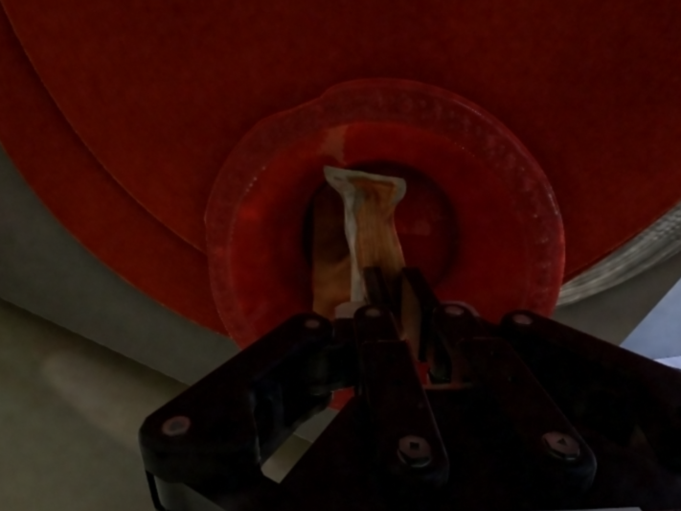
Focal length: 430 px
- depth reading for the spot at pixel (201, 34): 20.4 cm
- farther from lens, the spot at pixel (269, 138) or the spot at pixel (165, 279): the spot at pixel (165, 279)
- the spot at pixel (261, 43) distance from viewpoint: 20.2 cm
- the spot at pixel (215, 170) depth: 22.4 cm
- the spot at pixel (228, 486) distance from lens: 8.0 cm
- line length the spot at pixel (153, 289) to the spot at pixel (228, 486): 19.9 cm
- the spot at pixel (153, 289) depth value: 25.6 cm
